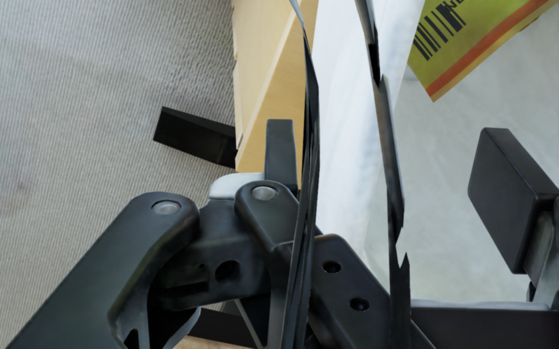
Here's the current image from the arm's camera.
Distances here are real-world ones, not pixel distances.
Input: What's the straight distance from the spot at (105, 216) over to the spot at (264, 29)?
Output: 37.1 inches
Input: Compare the depth of the spot at (105, 216) and the spot at (264, 29). Which is farther?
Output: the spot at (105, 216)
Input: What depth does the camera see the spot at (439, 280) at?
Output: 13.2 inches
